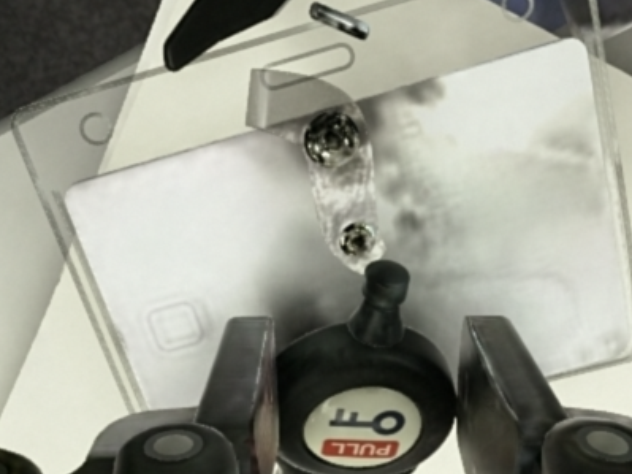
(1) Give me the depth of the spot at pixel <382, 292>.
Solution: 111 millimeters
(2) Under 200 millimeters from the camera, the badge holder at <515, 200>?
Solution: Yes
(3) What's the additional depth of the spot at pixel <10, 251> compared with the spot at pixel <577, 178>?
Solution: 60 millimeters
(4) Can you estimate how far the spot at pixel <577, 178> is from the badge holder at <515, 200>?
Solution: 11 millimeters
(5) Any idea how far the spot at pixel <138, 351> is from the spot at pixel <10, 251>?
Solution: 76 millimeters
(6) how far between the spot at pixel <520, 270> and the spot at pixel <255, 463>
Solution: 64 millimeters
